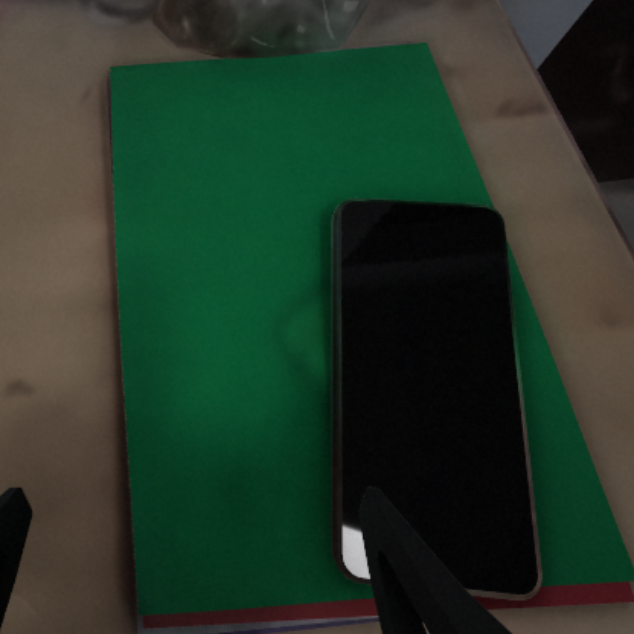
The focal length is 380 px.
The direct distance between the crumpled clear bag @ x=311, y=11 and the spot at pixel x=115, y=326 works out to 8.4 inches.
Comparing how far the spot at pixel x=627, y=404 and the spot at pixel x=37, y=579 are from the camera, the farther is the spot at pixel x=627, y=404.
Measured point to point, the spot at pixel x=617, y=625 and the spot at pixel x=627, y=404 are 3.6 inches apart.
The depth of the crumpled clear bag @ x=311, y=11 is 9.0 inches.
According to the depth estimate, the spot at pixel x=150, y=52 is 9.0 inches from the camera.
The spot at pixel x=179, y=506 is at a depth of 6.1 inches.
